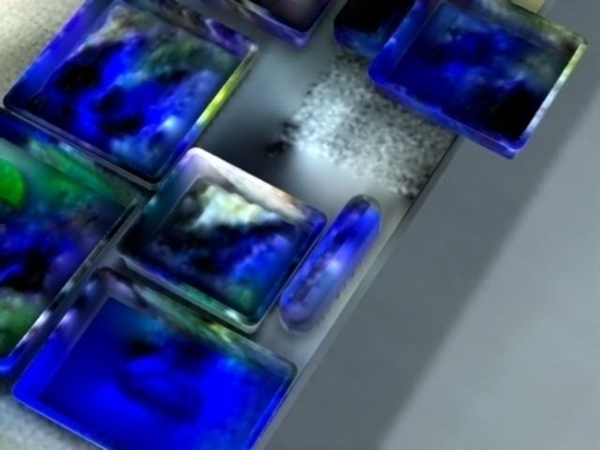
what is distance of the blue rounded block at 363,210 to the camera
A: 180 cm
B: 90 cm
C: 359 cm
B
What depth would a depth sensor at the camera report for point 471,442?
A: 87 cm
B: 167 cm
B
Find the depth of the blue crate at 78,163.
A: 94 cm
B: 146 cm
A
Compute the depth of point 172,290 in camera coordinates.
A: 40 cm
B: 136 cm
C: 60 cm
D: 91 cm
D
i need the depth for the empty blue box at 223,395
A: 44 cm
B: 22 cm
C: 88 cm
D: 176 cm
C
Give me the depth of point 240,365.
A: 35 cm
B: 55 cm
C: 89 cm
C
Tell me which of point 528,187 and point 124,132 is more distant from the lens.
A: point 124,132
B: point 528,187
B
